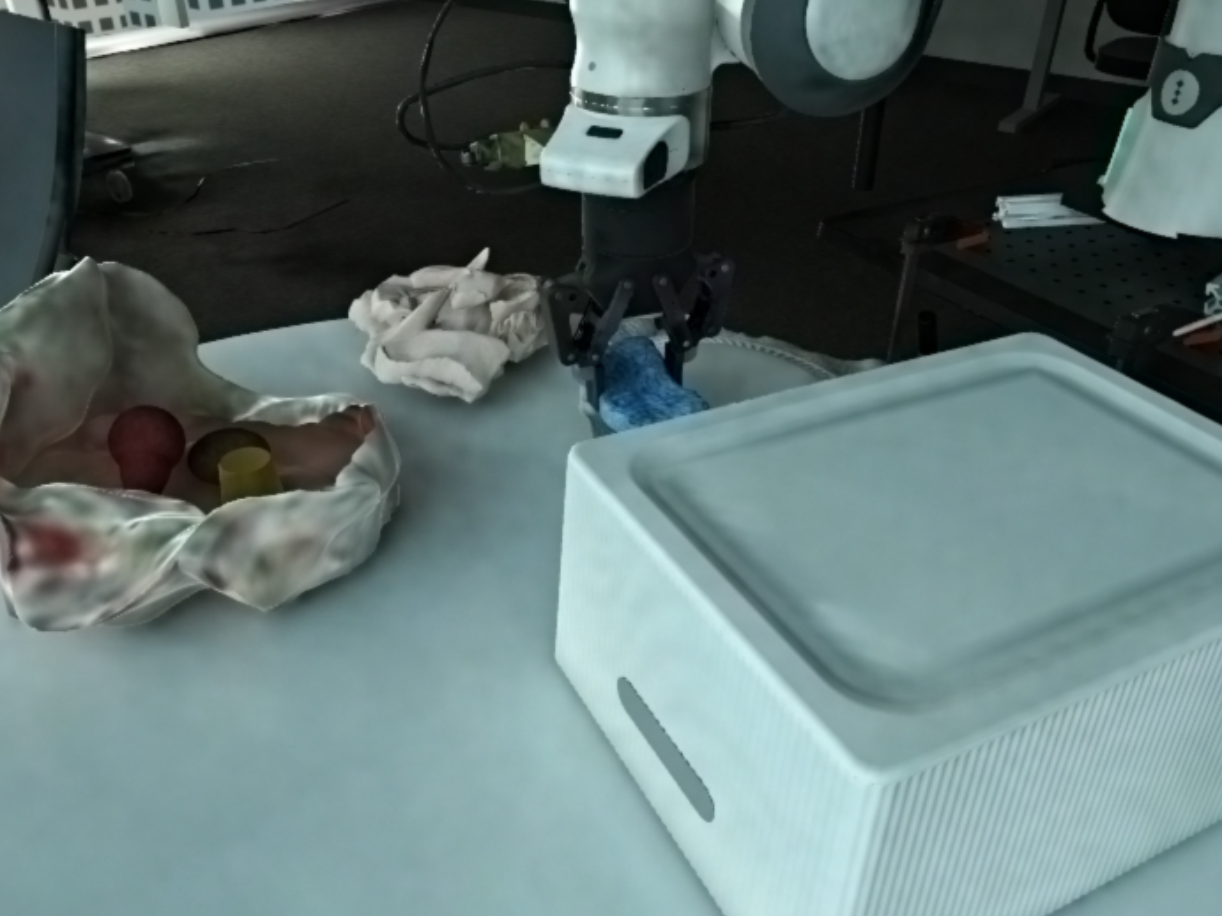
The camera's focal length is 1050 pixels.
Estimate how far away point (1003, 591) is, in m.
0.485
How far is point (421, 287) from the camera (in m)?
0.974
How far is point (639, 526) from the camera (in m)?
0.516
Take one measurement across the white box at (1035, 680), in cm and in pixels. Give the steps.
True size ~ 30.6 cm
Edge pixels: (864, 369), (1137, 866)
Apparent size = sqrt((1137 - 864)**2 + (866 - 369)**2) = 567 px
